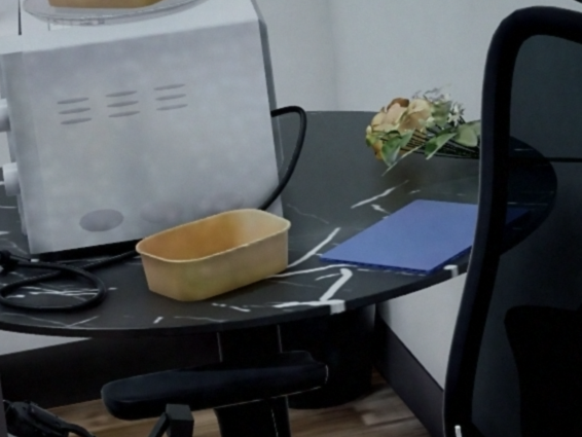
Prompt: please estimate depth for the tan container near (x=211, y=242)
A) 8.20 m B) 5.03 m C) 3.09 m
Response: C

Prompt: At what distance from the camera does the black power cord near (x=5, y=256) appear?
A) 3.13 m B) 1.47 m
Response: A

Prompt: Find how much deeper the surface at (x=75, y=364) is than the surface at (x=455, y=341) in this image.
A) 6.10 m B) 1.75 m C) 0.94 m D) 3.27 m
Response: B

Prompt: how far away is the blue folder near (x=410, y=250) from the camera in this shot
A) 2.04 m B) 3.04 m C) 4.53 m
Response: B

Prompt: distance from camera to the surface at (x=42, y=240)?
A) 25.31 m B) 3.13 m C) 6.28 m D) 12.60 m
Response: B

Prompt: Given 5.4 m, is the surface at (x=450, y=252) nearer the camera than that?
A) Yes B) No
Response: A

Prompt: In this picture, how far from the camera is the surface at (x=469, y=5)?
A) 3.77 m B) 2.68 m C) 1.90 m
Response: A

